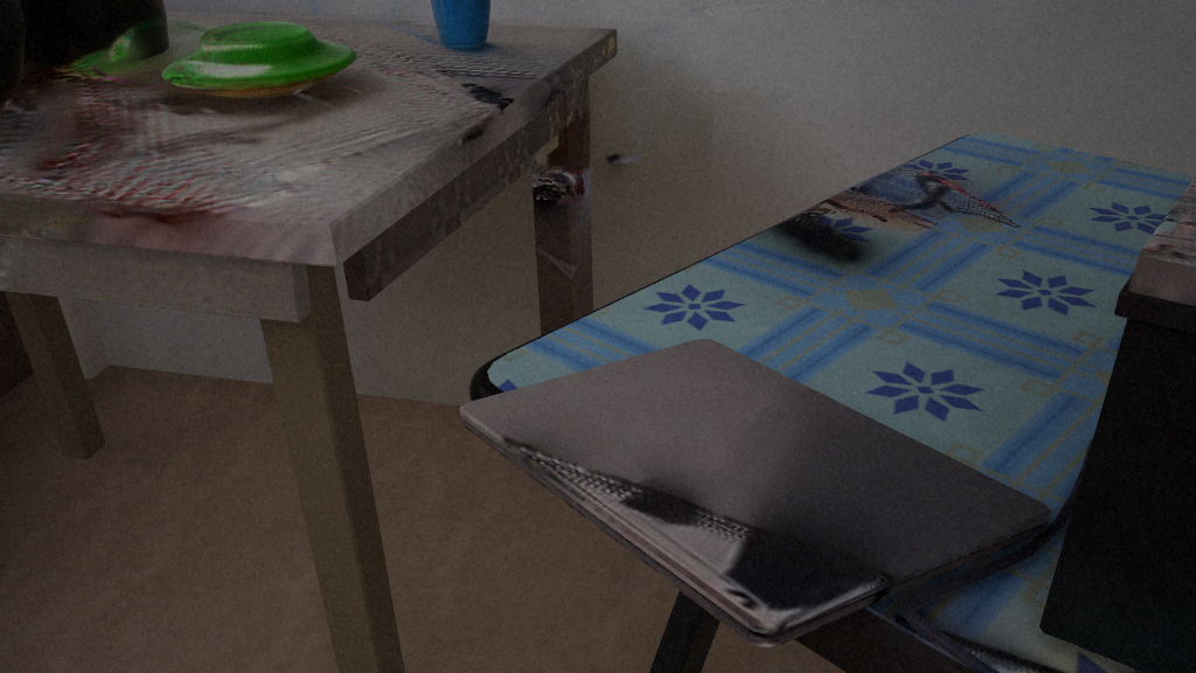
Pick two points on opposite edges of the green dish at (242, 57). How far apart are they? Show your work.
Physical size ≈ 21.3 cm
Opposite edges: (170, 63), (348, 47)
Size in the image = √((348 - 170)² + (63 - 47)²) = 179 px
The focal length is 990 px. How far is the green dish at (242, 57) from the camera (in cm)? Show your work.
Depth = focal length × physical size / size in the image = 990 × 21.3 / 179 = 117.8 cm
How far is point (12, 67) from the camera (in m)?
1.130
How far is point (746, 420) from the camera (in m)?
0.681
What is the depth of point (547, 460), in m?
0.647
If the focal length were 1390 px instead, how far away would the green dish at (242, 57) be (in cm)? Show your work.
Depth = focal length × physical size / size in the image = 1390 × 21.3 / 179 = 165.4 cm
